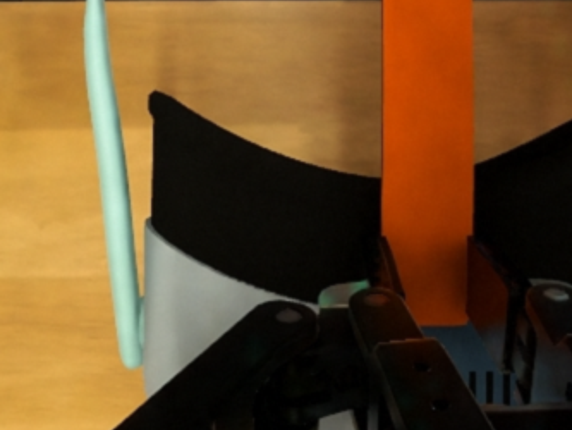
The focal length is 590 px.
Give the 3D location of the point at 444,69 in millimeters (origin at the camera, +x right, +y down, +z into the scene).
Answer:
(43, -40, 157)

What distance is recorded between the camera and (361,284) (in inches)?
5.54

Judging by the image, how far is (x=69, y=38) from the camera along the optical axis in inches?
12.37

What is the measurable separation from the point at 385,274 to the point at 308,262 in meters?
0.04

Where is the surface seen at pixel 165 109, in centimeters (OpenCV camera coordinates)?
(-3.7, -3.3, 18.3)

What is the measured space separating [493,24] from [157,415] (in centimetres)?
29.3

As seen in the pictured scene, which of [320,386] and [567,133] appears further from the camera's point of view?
[567,133]

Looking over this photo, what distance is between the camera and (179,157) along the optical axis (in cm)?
18.3

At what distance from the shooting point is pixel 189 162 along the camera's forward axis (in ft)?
0.59

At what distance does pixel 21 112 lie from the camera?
31.5 centimetres

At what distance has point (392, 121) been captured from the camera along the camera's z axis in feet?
0.52

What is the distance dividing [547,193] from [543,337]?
74 mm

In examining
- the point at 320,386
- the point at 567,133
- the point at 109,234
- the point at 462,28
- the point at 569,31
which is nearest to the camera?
the point at 320,386

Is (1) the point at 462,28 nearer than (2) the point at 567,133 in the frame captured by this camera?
Yes

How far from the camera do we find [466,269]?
6.28 inches

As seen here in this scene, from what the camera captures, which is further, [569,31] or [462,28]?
[569,31]

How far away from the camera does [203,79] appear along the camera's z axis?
0.32 metres

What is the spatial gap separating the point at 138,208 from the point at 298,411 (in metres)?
0.22

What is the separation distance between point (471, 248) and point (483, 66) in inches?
7.61

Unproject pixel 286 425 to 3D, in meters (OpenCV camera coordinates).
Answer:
(0.000, 0.042, 0.121)

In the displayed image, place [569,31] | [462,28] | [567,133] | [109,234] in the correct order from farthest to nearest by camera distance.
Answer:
1. [569,31]
2. [567,133]
3. [109,234]
4. [462,28]

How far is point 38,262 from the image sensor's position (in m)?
0.32

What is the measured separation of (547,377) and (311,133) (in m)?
0.22
